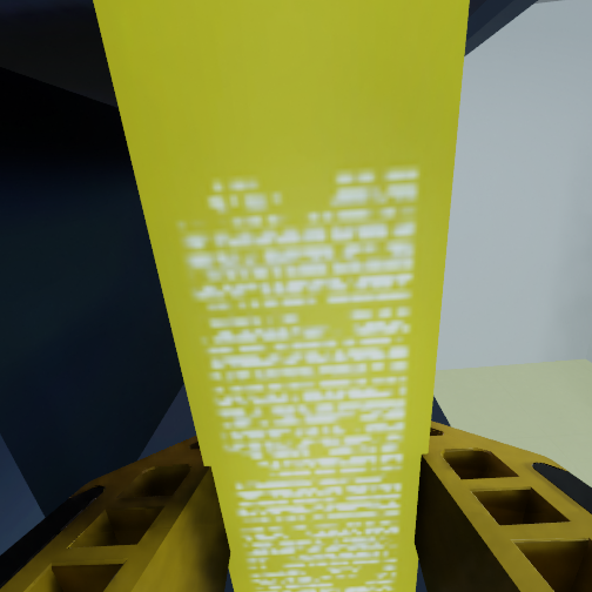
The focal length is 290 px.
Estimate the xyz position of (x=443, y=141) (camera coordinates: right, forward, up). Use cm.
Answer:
(2.3, 4.2, 2.4)

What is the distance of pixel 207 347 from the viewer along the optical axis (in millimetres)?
58

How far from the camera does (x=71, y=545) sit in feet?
0.174

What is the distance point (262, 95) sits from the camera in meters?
0.040

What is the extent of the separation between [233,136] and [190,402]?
0.051 m

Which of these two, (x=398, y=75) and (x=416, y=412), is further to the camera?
(x=416, y=412)

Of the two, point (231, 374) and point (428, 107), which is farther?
point (231, 374)

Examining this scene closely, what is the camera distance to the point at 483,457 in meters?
0.068

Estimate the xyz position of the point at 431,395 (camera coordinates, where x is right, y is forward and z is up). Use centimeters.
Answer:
(2.8, 6.1, -2.0)

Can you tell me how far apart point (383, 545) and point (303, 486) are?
3.0 centimetres

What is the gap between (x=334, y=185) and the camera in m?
0.045

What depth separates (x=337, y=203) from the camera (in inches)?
1.82

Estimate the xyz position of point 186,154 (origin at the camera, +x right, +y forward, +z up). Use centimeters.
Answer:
(-1.7, 4.4, 2.2)

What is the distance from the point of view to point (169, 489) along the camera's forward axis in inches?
2.97

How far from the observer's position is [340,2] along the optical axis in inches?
1.39

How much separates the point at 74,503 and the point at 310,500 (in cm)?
4.8

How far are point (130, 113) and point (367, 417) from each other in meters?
0.069

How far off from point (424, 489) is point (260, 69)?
0.284ft

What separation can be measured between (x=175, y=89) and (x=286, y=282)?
33mm

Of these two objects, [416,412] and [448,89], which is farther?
[416,412]

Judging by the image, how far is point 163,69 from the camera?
40mm
